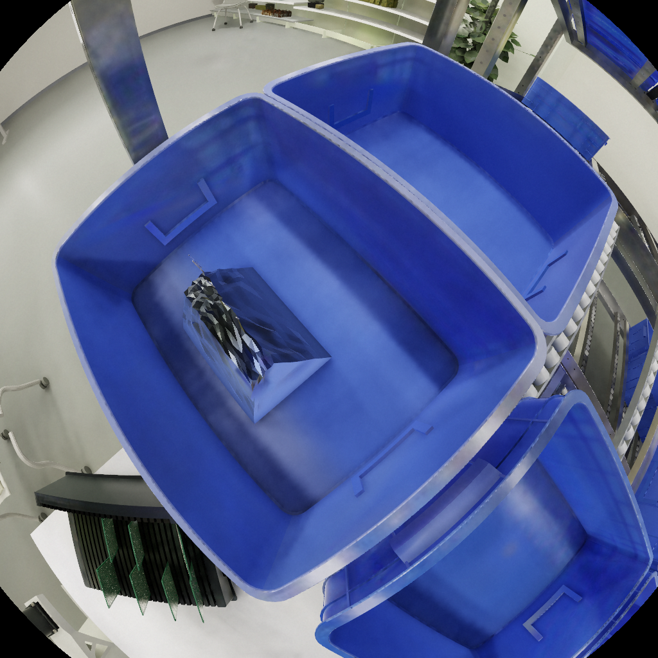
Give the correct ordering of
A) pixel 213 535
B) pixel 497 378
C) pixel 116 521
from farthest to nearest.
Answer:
pixel 116 521, pixel 497 378, pixel 213 535

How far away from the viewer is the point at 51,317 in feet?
3.43

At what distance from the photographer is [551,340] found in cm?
36.8

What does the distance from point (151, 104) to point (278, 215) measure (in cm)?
24.4

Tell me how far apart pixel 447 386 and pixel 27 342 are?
6.399 feet

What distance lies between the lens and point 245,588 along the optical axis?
0.500ft

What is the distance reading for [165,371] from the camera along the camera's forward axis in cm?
33.6

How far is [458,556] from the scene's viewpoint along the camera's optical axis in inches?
11.50

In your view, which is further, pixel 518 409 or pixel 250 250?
pixel 250 250

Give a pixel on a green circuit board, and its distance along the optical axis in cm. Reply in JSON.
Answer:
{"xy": [110, 569], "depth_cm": 21.5}

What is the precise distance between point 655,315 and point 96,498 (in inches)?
47.74

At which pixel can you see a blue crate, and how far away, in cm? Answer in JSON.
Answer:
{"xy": [301, 524], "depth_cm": 27.4}

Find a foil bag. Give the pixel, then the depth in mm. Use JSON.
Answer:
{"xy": [260, 343], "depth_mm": 258}

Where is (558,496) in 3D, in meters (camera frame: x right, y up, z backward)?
(0.371, -0.270, -0.304)

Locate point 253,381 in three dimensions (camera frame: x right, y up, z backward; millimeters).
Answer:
(-69, -48, -253)

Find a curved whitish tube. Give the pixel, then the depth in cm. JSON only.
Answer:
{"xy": [36, 464], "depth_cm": 56.7}

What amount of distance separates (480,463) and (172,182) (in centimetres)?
44.9

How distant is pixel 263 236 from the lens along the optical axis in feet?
1.29

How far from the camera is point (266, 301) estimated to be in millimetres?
335

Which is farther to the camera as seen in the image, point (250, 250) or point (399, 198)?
point (250, 250)

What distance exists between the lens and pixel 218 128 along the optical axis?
27.1cm
